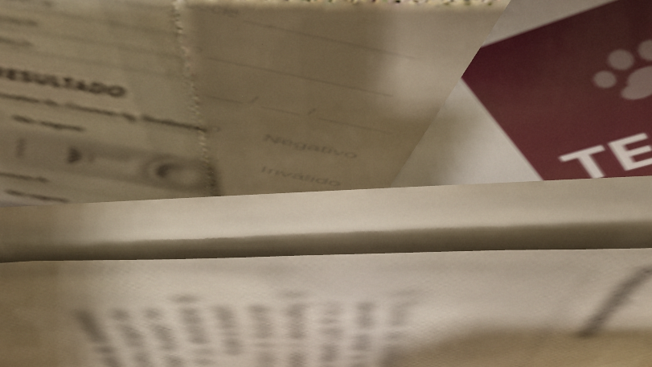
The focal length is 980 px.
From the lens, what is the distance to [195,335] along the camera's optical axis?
94 millimetres

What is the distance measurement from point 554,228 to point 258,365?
36 mm

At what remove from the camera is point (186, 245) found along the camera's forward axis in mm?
83

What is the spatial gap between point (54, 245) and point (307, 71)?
0.232 ft

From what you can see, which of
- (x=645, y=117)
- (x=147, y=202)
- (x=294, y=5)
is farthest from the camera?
(x=645, y=117)

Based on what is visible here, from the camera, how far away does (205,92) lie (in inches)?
5.99

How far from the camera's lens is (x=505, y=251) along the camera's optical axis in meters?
0.08

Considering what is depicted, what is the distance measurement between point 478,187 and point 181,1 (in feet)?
0.23

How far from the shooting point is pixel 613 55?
14.2cm

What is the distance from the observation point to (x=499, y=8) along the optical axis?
0.439 feet

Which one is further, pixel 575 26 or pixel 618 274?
pixel 575 26

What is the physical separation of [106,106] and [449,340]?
0.268 ft

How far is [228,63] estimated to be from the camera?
0.15m

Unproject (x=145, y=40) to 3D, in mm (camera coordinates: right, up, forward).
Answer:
(-26, 20, 142)

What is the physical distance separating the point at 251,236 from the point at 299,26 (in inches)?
2.44

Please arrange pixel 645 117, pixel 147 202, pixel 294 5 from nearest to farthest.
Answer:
pixel 147 202 < pixel 294 5 < pixel 645 117

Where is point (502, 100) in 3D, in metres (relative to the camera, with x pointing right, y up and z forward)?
(0.027, 0.013, 0.152)

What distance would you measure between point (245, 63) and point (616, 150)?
0.209ft

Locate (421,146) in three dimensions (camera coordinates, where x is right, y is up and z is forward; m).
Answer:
(0.016, 0.006, 0.164)

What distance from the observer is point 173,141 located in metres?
0.16

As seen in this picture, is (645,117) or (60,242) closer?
(60,242)

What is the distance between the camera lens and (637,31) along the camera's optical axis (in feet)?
0.45
